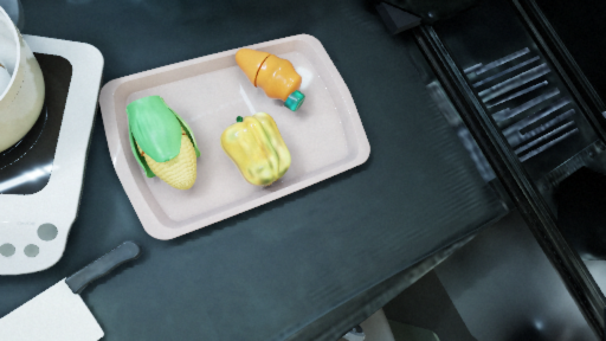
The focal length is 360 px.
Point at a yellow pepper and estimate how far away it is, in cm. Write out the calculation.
Pixel: (257, 162)
Edge pixels: (236, 118), (280, 178)
Span in pixels = √((280 - 236)² + (178 - 118)²) = 74 px
True span ≈ 6.4 cm
Depth = focal length × true span / span in pixels = 360 × 6.4 / 74 = 31.1 cm
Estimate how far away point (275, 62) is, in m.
0.328
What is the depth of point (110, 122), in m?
0.305
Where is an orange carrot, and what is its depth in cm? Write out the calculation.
Pixel: (265, 69)
Edge pixels: (262, 89), (280, 58)
Span in pixels = √((280 - 262)² + (89 - 58)²) = 36 px
True span ≈ 3.3 cm
Depth = focal length × true span / span in pixels = 360 × 3.3 / 36 = 33.0 cm
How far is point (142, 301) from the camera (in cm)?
28.7
